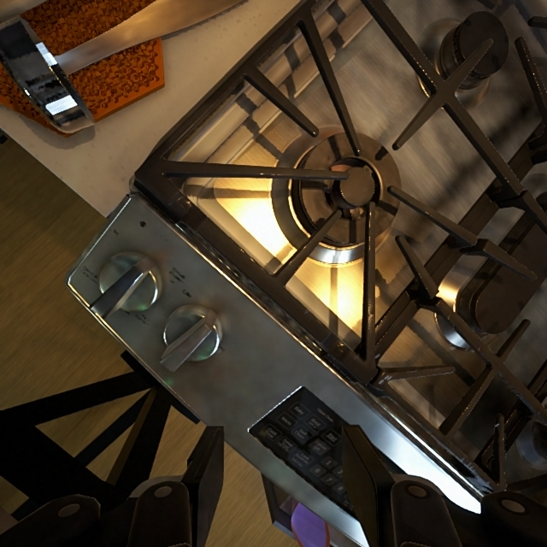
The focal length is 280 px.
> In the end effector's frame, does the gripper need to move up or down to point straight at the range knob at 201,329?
up
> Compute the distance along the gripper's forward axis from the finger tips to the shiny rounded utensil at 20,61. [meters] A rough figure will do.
0.04 m
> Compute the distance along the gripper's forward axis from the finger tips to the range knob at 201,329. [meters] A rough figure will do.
0.11 m
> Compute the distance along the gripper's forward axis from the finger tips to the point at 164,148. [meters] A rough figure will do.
0.09 m
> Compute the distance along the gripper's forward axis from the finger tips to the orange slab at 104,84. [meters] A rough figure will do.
0.10 m
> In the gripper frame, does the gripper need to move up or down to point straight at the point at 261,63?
up
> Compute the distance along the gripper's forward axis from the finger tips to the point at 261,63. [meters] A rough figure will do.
0.12 m
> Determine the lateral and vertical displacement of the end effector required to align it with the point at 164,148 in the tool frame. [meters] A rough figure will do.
left: 0.09 m, up: 0.18 m
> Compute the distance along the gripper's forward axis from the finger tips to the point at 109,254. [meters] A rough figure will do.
0.12 m
